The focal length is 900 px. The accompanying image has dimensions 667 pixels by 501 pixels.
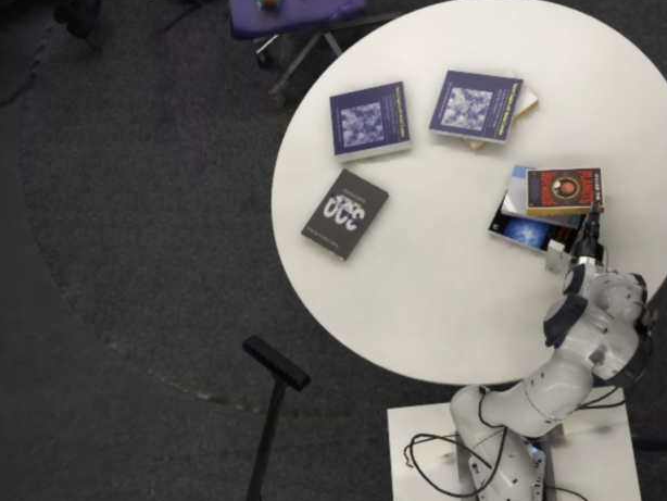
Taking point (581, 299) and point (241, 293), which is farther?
point (241, 293)

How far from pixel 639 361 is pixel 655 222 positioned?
75.8 cm

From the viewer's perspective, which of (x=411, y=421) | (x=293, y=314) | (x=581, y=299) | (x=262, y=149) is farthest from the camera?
(x=262, y=149)

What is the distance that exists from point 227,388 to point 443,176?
4.111 feet

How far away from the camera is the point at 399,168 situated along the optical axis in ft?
8.64

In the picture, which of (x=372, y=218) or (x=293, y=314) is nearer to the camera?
(x=372, y=218)

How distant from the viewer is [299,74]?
3709 mm

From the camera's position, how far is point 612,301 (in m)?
1.79

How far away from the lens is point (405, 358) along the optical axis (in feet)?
8.01

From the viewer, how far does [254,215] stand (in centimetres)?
353.9

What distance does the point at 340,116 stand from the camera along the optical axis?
8.864 feet

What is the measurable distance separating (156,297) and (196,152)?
0.63 metres

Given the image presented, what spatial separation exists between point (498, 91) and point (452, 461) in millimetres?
1052

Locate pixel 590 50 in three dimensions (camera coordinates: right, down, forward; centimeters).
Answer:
(74.2, -57.8, 259.7)

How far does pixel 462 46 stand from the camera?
2.71 m

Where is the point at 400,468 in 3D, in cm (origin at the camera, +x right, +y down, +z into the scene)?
(17.3, 56.5, 231.9)

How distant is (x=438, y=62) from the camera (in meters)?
2.72

